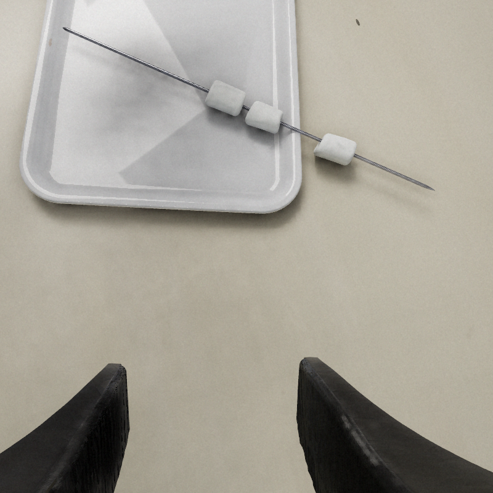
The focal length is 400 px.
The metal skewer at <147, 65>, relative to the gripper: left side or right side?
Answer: left
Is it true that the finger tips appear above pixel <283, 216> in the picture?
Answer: no
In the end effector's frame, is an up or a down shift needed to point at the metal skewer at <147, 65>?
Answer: up
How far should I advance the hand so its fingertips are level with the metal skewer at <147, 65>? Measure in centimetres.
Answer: 22.4
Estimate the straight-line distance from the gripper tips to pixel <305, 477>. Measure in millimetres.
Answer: 170
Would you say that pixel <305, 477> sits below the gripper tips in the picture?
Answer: yes
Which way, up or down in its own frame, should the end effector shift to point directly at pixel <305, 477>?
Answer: down
